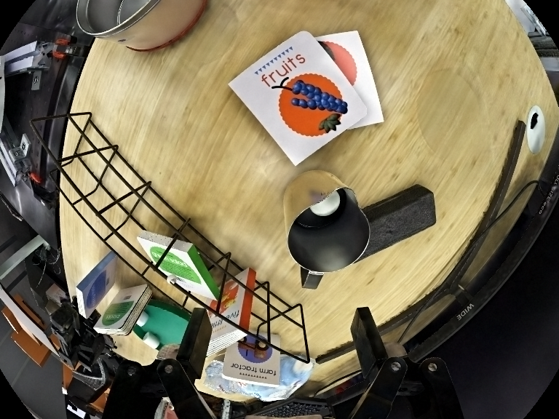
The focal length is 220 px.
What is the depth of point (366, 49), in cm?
17.9
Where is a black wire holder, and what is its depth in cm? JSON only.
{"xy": [172, 276], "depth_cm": 16.0}
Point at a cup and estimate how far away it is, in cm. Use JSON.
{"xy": [312, 252], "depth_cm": 21.4}
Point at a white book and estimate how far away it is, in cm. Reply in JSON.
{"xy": [297, 114], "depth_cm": 18.6}
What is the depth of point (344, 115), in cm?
18.5
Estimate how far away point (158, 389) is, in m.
0.067
